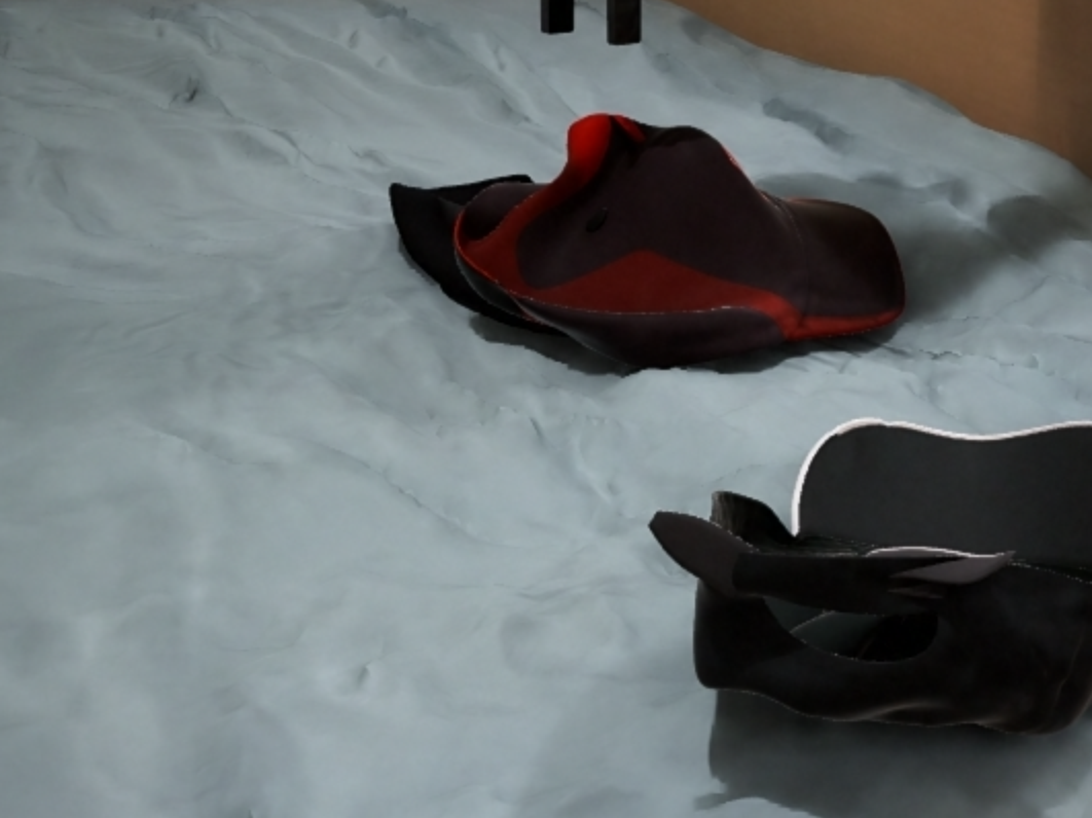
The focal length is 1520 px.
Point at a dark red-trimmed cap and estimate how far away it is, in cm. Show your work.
Position in the image: (560, 251)
Endpoints: (520, 183), (852, 332)
Size in the image = sqrt((852 - 520)^2 + (332 - 183)^2) = 364 px
Physical size: about 22.0 cm
Distance = focal length * physical size / size in the image = 1520 * 22.0 / 364 = 91.9 cm
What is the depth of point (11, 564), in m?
0.659
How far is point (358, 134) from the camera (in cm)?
123.1
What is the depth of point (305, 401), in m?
0.786
